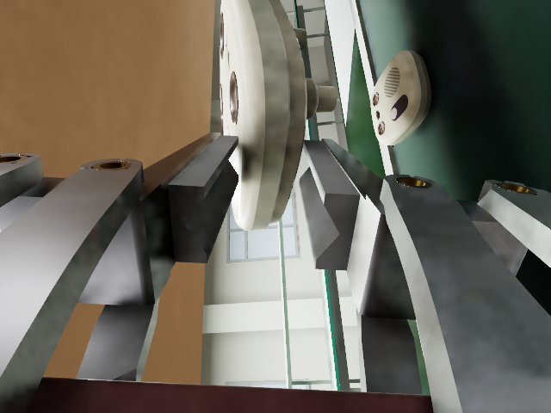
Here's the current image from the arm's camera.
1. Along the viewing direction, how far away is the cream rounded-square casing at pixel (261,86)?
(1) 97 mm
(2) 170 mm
(1) 97 mm
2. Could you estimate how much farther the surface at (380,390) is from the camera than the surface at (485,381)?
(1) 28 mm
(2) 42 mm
(1) 28 mm
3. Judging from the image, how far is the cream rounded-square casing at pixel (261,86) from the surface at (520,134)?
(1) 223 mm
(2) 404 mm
(1) 223 mm
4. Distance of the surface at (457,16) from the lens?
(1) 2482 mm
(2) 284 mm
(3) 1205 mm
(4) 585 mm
(2) 284 mm
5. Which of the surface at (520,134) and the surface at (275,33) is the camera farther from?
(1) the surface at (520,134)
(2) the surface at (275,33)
(1) the surface at (520,134)
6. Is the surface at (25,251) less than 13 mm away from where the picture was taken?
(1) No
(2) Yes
(1) No
